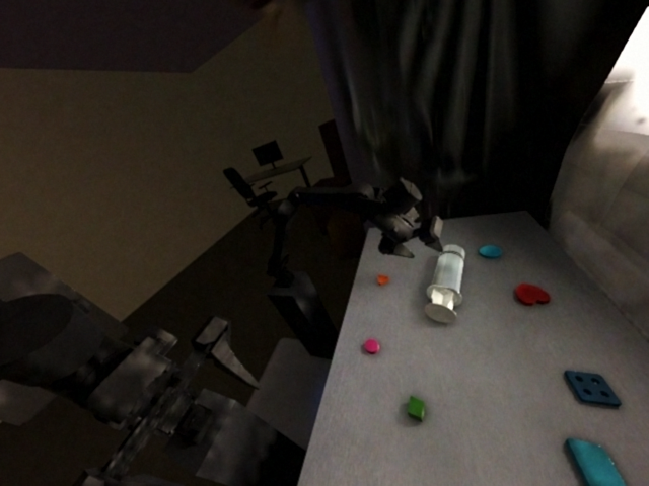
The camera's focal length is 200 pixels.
From the camera's viewpoint, is the syringe near column 441, row 291 closer in than the teal block near column 594, row 455?
no
Which object lies further away from the lens, the green cube near column 418, row 405 or the surface at column 397, row 310?
the surface at column 397, row 310
So how far away from us is the blue block near column 597, row 398 in this picture? Answer in cm.
33.7 centimetres
Roughly how far is the syringe near column 441, row 291 from the blue block near column 597, row 398 in the actual scene? Answer in cm.
28.3 centimetres
depth of the surface at column 60, row 395
Answer in cm.
19.4 centimetres
